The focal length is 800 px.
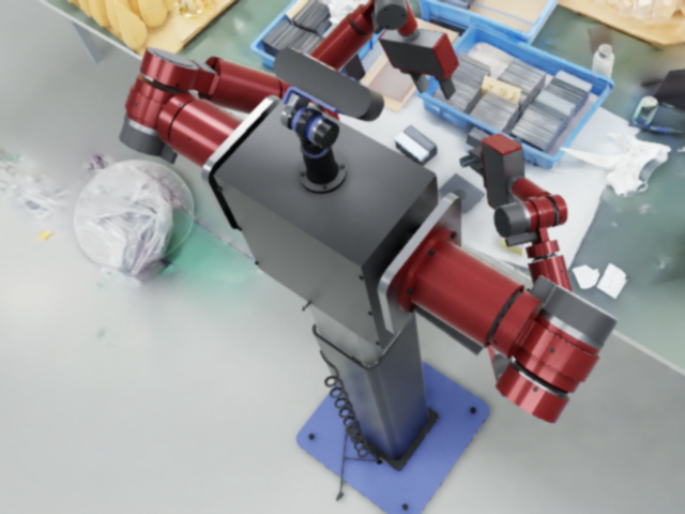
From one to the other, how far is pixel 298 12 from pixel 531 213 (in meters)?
0.954

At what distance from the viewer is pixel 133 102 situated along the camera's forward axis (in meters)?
1.381

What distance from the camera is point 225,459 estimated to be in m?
2.349

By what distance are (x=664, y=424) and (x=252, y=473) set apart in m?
1.180

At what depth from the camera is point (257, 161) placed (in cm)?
119.9

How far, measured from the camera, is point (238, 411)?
7.918 ft

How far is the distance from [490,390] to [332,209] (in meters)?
1.362

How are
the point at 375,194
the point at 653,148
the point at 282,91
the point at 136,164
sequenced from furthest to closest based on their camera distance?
the point at 136,164, the point at 653,148, the point at 282,91, the point at 375,194

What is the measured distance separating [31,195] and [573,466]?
207.1 centimetres

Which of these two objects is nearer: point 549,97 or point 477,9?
point 549,97

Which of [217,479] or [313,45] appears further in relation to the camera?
[217,479]

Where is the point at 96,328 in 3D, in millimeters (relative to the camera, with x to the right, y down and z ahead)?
(-807, 234, 2612)

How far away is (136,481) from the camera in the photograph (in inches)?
92.69

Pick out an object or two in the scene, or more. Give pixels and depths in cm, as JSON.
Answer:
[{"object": "white paper note", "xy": [588, 281], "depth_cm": 162.7}, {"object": "brown cardboard sign", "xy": [496, 86], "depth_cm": 181.0}, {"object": "whitish plastic sack", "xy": [119, 233], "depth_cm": 263.6}]

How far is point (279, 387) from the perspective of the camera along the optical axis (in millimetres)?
2432

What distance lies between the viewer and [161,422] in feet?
7.972

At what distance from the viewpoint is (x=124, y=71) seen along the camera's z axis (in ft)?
10.275

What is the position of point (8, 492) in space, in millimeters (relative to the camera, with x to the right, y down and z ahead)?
(-1005, 706, 2391)
